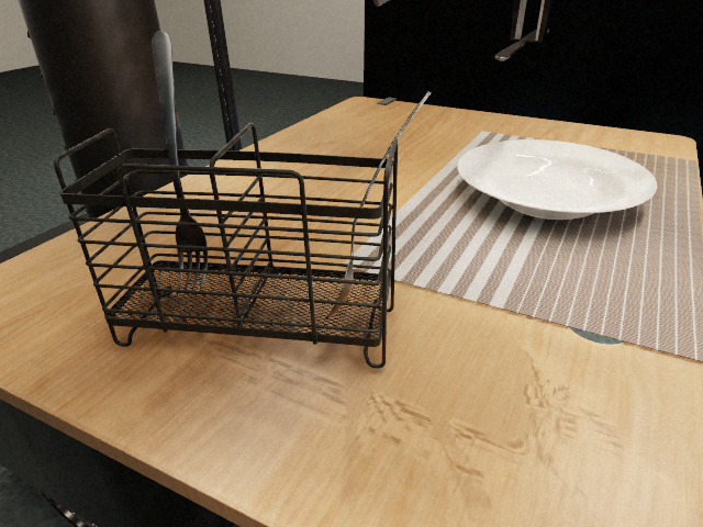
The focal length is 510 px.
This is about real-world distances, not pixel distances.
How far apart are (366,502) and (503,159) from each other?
1.537ft

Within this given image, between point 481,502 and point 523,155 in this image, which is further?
point 523,155

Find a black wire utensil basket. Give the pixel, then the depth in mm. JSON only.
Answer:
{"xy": [130, 198], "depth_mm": 307}

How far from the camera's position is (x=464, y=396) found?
1.096 feet

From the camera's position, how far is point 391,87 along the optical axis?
2.00 metres

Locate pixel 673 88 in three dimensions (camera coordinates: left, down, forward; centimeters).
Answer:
(-97.1, -52.7, 150.0)

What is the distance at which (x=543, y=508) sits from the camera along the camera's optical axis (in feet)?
0.87

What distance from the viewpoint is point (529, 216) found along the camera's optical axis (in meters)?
0.55

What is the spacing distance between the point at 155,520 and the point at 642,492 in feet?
2.15

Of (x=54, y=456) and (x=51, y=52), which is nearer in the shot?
(x=51, y=52)

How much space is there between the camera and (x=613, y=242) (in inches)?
19.50

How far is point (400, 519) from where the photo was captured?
0.868 feet

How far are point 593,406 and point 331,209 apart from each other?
210mm

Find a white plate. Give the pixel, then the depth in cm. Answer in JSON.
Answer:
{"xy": [495, 166], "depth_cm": 61.3}

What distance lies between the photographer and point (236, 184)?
0.65 m

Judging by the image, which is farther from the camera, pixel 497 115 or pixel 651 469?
pixel 497 115

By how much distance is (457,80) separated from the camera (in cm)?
185.8

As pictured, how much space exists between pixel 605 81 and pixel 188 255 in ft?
5.39

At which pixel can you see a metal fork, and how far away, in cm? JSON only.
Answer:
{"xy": [159, 37], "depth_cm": 36.5}

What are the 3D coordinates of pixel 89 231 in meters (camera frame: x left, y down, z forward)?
(0.170, -0.021, 0.343)
